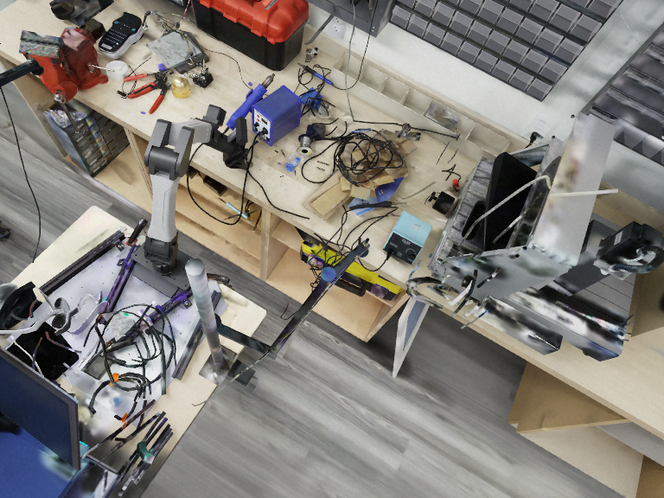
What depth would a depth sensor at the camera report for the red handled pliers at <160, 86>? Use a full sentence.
The distance between the lens and the red handled pliers at <160, 86> is 1.66 m.
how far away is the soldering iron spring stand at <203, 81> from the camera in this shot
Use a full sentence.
The estimated depth of the soldering iron spring stand at <203, 81> from the camera is 1.68 m.
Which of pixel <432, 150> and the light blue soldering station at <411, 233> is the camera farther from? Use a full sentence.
Ranking pixel <432, 150> and the light blue soldering station at <411, 233> by depth, the farther comes out as pixel <432, 150>.
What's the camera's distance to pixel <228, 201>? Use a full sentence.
The distance from the camera to pixel <228, 201> is 1.85 m.
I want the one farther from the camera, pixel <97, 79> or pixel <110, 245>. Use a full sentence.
Looking at pixel <97, 79> and pixel <110, 245>, the one further back is pixel <97, 79>.
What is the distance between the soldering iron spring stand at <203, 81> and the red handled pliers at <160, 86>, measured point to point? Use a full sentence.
The distance of the soldering iron spring stand at <203, 81> from the red handled pliers at <160, 86> is about 0.16 m.
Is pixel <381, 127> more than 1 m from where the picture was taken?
yes
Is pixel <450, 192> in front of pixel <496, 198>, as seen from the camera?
no
